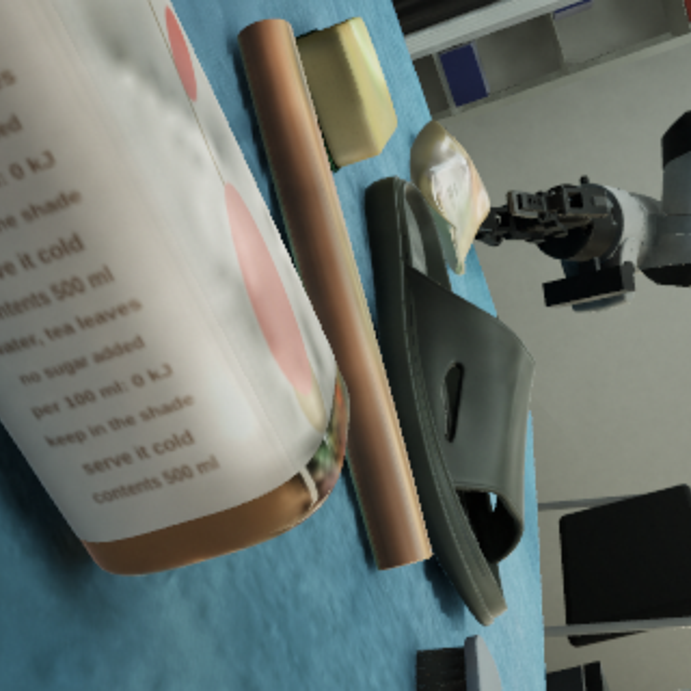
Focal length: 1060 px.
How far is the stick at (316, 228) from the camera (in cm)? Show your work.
Actual span: about 23.6 cm
Edge pixels: (261, 19), (405, 565)
Apparent span = sqrt((405 - 261)^2 + (565 - 19)^2) = 565 px
Distance from the camera = focal length * actual span / apparent span = 1060 * 23.6 / 565 = 44.3 cm
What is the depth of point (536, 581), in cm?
86.2
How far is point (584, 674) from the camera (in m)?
1.00
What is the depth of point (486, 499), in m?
0.60
